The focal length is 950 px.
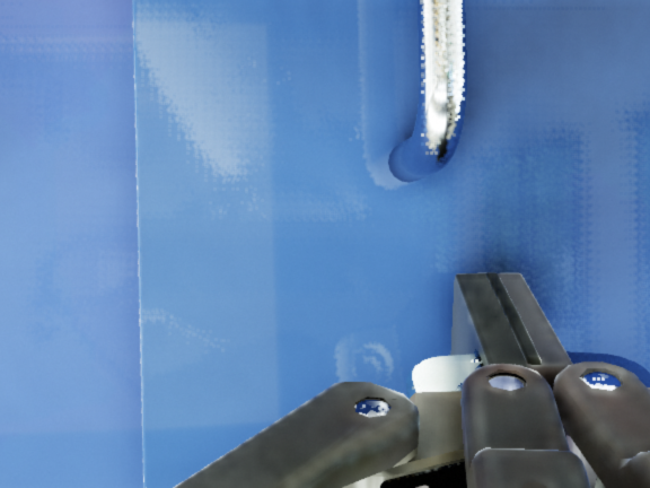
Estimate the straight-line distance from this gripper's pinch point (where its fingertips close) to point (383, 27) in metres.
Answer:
0.058

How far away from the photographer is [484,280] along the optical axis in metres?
0.165

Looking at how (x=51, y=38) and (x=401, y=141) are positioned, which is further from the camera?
(x=51, y=38)

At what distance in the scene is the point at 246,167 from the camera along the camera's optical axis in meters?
0.172

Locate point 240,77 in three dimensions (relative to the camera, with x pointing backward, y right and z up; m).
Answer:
(-0.173, -0.015, 0.030)

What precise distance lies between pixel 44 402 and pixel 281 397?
69mm

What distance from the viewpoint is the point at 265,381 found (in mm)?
172

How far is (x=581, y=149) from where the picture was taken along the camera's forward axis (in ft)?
0.593

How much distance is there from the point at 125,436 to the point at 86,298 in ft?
0.106

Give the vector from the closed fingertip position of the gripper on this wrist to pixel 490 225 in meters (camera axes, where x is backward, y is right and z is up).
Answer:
(-0.004, 0.002, 0.018)

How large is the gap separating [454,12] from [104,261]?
10.4cm

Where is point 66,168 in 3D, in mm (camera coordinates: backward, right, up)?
(-214, -59, 17)

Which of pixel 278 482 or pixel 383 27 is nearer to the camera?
pixel 278 482

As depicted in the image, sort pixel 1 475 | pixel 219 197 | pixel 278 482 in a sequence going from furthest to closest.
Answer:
pixel 1 475 > pixel 219 197 > pixel 278 482

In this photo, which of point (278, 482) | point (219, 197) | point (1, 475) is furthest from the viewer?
point (1, 475)

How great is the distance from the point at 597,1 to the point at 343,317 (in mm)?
77

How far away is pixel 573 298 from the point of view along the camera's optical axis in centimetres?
18.0

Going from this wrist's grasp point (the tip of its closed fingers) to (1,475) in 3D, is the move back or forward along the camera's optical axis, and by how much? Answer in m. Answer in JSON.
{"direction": "forward", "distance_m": 0.038}

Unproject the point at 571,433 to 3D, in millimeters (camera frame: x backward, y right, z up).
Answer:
(-122, 31, -24)

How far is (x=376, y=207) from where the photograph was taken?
175 mm

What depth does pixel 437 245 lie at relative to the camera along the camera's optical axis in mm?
177

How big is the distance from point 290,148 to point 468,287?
41mm

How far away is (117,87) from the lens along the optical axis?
0.215 meters

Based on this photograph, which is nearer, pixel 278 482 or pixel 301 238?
pixel 278 482

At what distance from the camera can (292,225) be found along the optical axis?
0.173 meters

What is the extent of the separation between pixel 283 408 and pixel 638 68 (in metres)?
0.092

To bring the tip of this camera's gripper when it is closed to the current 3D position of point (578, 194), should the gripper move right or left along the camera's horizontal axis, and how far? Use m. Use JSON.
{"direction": "right", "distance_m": 0.019}
